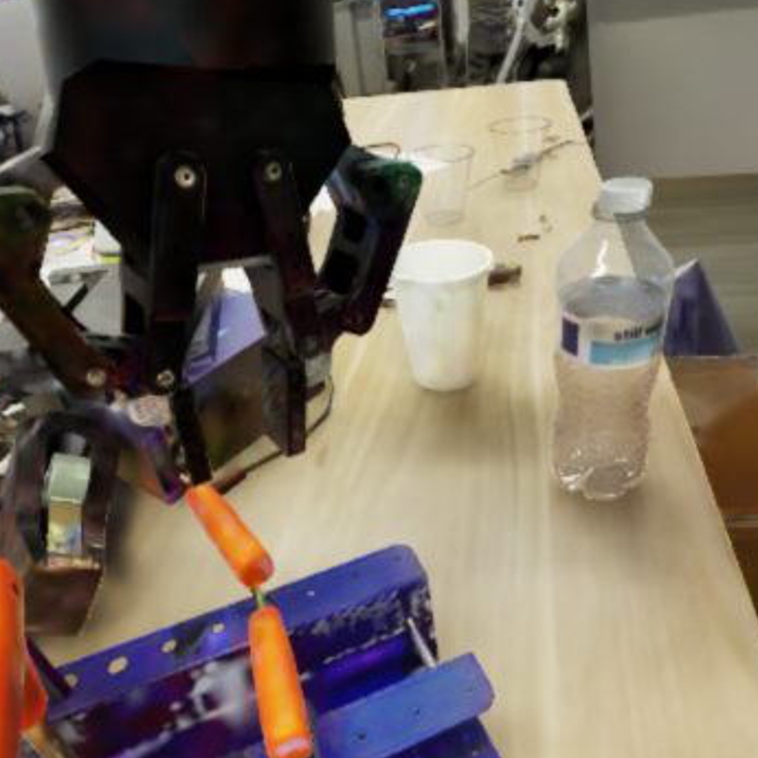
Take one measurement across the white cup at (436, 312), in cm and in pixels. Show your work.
Actual size: about 12.9 cm
Opposite edges: (428, 386), (444, 239)
Apparent size = sqrt((444 - 428)^2 + (386 - 239)^2) = 148 px
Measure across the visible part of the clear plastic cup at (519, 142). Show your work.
Actual size: about 12.2 cm
Opposite edges: (519, 116), (519, 191)
Apparent size = 191 - 116 = 75 px
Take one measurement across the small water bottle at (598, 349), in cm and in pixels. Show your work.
Actual size: about 5.8 cm
Opposite edges: (555, 347), (660, 352)
Apparent size = sqrt((660 - 555)^2 + (352 - 347)^2) = 105 px
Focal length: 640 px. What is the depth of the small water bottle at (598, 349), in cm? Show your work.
Depth = focal length * actual size / apparent size = 640 * 5.8 / 105 = 35.4 cm
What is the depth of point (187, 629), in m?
0.278
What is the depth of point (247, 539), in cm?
24.0
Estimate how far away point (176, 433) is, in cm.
20.3
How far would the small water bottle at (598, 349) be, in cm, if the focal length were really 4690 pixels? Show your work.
Depth = focal length * actual size / apparent size = 4690 * 5.8 / 105 = 259.1 cm
